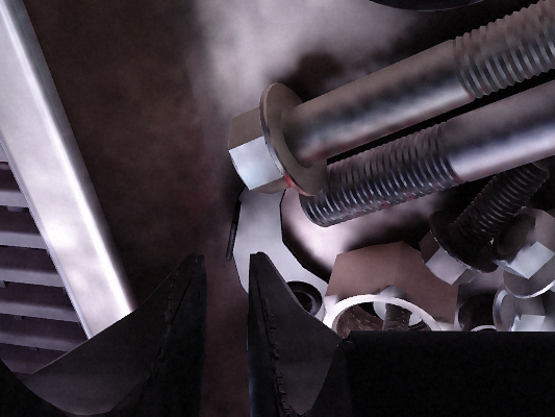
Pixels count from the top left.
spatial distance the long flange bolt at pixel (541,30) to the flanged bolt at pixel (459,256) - 4.1 cm
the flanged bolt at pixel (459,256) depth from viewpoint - 13.4 cm
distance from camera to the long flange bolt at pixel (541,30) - 11.0 cm
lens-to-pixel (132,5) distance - 12.5 cm
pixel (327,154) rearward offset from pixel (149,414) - 4.5 cm
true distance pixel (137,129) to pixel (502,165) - 5.9 cm
